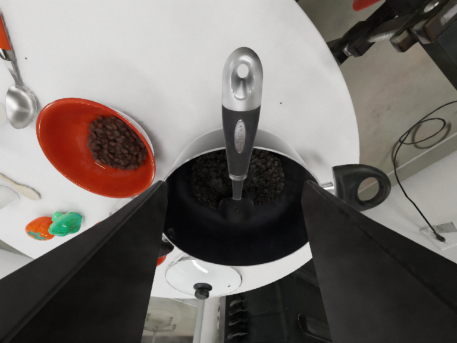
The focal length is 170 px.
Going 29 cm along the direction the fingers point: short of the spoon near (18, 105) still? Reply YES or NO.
NO
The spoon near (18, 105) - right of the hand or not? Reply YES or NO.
NO
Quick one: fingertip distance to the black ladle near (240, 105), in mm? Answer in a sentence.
The separation between the fingertips and the black ladle near (240, 105) measures 64 mm.
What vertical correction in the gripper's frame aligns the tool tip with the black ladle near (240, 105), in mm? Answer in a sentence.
For the arm to point straight at the black ladle near (240, 105), its up/down shift in the tool frame is 38 mm up.
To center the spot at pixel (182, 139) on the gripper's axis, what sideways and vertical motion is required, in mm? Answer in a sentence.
In the gripper frame, pointing the fingers straight at the spot at pixel (182, 139) calls for a shift of 83 mm to the left and 17 mm down.
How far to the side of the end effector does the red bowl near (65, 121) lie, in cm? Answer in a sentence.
The arm's lateral step to align the jaws with the red bowl near (65, 121) is 24.3 cm to the left.
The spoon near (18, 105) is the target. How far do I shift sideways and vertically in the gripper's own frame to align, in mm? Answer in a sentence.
Aligning the claw with the spoon near (18, 105) in the gripper's frame takes 327 mm to the left and 38 mm up.
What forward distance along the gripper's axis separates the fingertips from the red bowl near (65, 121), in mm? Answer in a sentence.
Counting only the direction the gripper points, the red bowl near (65, 121) is ahead of the jaw tips by 185 mm.
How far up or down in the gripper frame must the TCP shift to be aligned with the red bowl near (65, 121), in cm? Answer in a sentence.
The up/down move of the end effector in its own frame that lines it up with the red bowl near (65, 121) is 1.7 cm up.
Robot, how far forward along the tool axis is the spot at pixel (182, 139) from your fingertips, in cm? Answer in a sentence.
Depth-wise, along the approach, the spot at pixel (182, 139) lies in front of the fingers by 21.9 cm.
